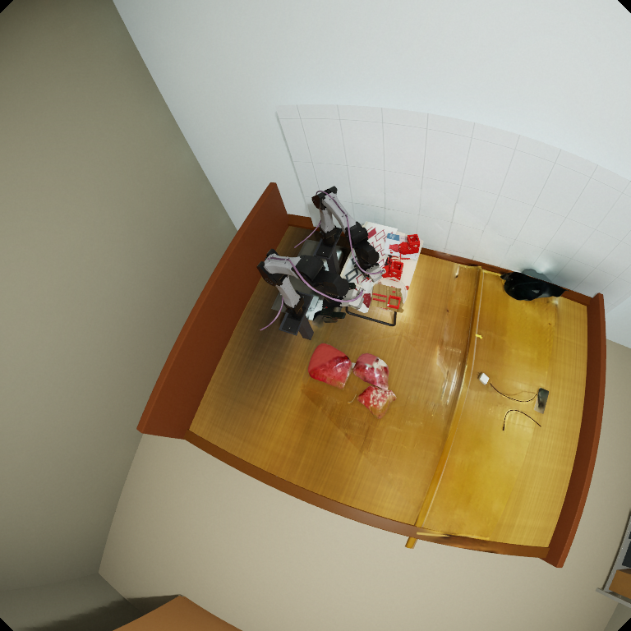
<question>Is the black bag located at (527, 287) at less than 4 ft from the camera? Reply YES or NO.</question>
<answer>NO.</answer>
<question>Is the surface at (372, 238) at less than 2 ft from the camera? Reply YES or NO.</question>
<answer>NO.</answer>
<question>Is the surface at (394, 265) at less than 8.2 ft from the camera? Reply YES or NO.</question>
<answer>YES.</answer>
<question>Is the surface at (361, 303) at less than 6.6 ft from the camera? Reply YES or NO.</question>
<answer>YES.</answer>
